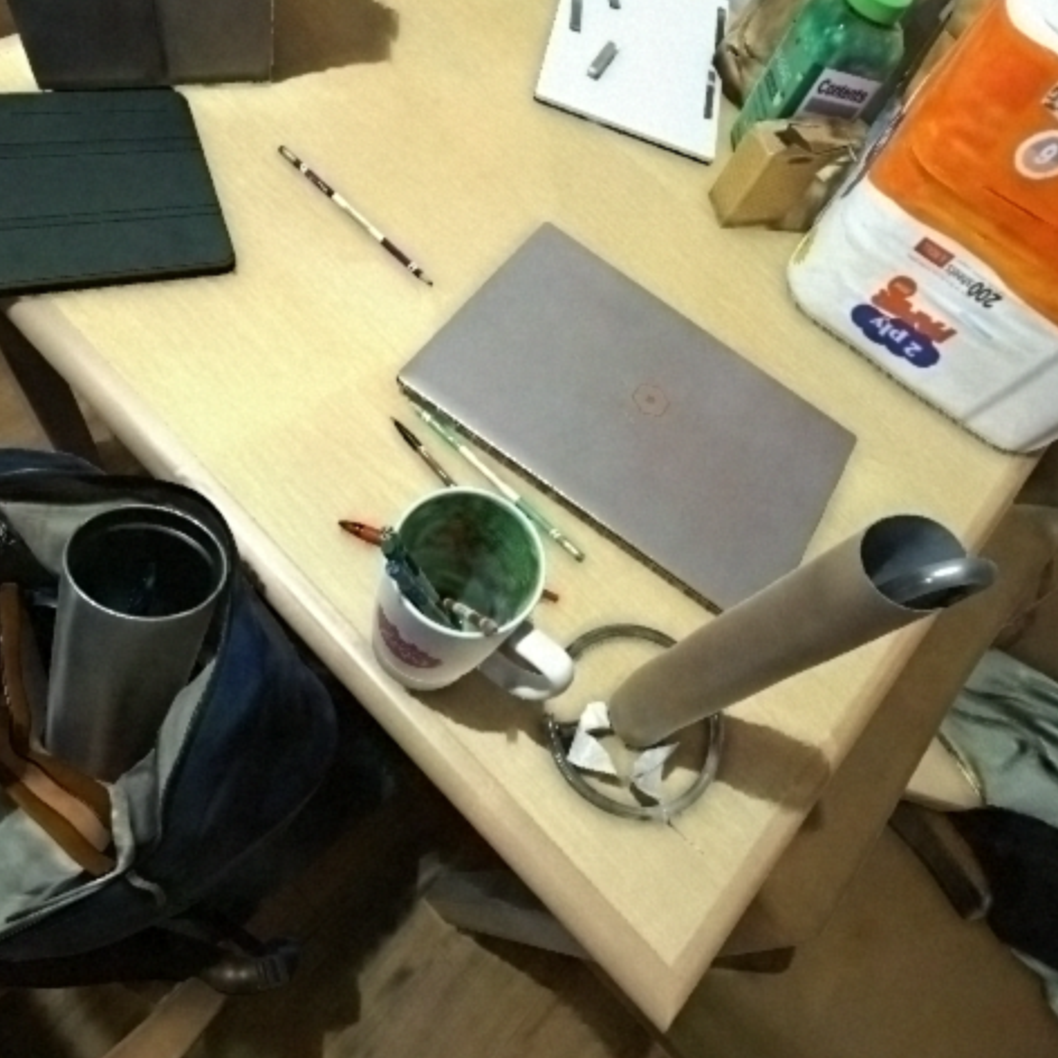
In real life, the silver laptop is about 0.344 m long.
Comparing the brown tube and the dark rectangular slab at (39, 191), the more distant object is the dark rectangular slab.
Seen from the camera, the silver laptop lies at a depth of 0.653 m.
